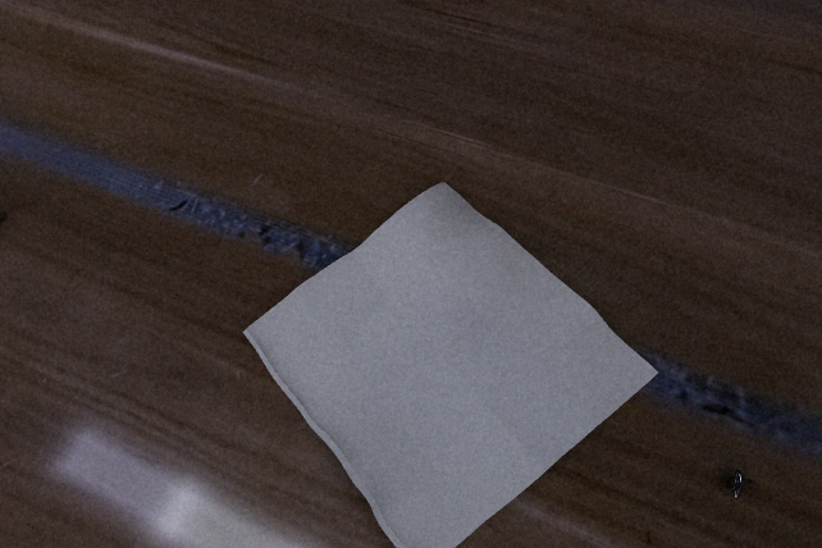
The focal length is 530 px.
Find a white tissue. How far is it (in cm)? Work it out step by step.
Position in the image: (443, 365)
Edges: (349, 252), (540, 476)
Size in the image = sqrt((540 - 349)**2 + (476 - 252)**2) = 294 px
True size ~ 14.6 cm
Depth = focal length * true size / size in the image = 530 * 14.6 / 294 = 26.3 cm
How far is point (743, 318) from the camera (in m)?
0.263
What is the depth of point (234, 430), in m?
0.270
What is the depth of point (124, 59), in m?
0.375
